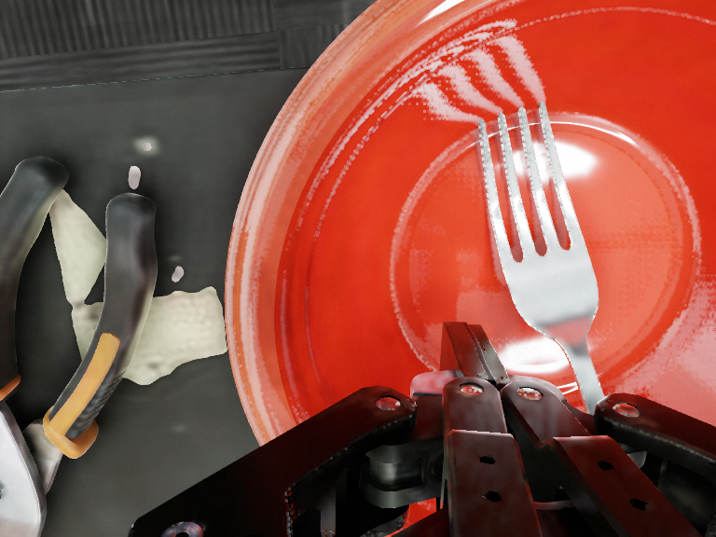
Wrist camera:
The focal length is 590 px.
**What's the camera depth reading for the point at column 442, row 68 in inches?**
5.1

**So how far is the metal utensil located at column 547, row 300 from the point at column 486, row 140 in inches?**
2.0

**Estimate the distance between the camera and the point at column 129, row 41. I need it in inches.**
33.8

**In terms of distance from the camera, by what margin does the point at column 85, row 527 exceed the metal utensil located at column 547, row 300 in inches?**
1.8

**Check which of the point at column 121, row 41 and the point at column 1, row 190 is farther from the camera.**
point at column 121, row 41

**So how far away from us is the point at column 486, row 140 in this picture in inches?**
6.6

**how far away is the point at column 512, row 164 from the camera in this shot
I need it in inches.**
6.7

